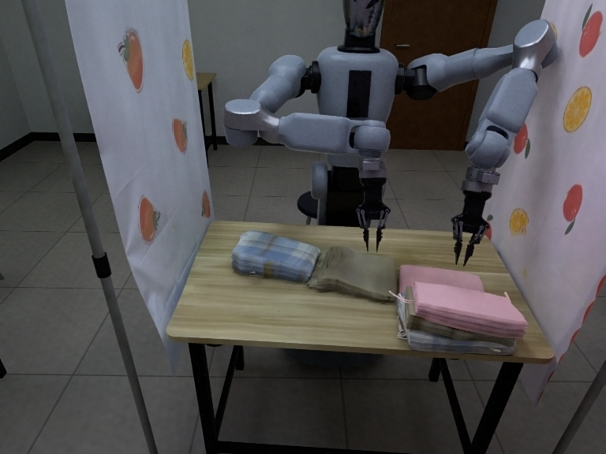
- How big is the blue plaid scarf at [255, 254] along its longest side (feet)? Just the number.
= 0.8
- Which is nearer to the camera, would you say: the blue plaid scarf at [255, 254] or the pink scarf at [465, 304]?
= pink scarf
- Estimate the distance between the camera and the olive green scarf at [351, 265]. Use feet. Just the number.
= 4.3
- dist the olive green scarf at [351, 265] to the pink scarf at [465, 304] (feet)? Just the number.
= 1.3
